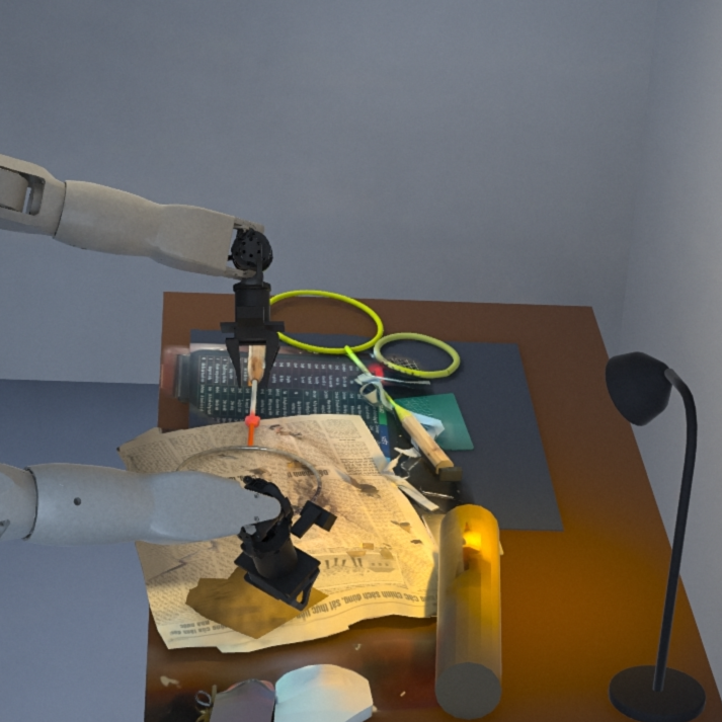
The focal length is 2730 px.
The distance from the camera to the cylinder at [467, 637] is 3.60 metres.
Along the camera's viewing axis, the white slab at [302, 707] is 3.55 metres out.
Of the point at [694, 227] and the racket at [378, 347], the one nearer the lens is the racket at [378, 347].
